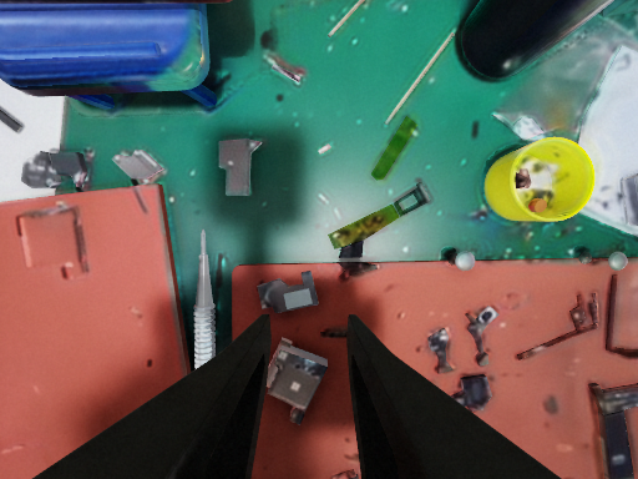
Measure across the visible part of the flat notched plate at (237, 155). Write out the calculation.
Physical size: about 3.1 cm
Opposite edges: (240, 139), (240, 195)
Size in pixels = 195 - 139 = 56 px
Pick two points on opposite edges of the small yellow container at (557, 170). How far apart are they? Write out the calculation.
Physical size: about 4.0 cm
Opposite edges: (540, 139), (540, 220)
Size in pixels = 220 - 139 = 81 px
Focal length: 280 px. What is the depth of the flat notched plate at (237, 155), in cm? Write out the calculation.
Distance = focal length * physical size / size in pixels = 280 * 3.1 / 56 = 15.5 cm
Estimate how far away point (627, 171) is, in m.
0.16
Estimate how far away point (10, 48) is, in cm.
10.3
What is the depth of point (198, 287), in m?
0.16
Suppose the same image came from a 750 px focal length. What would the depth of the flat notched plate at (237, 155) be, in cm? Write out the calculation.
Distance = focal length * physical size / size in pixels = 750 * 3.1 / 56 = 41.5 cm
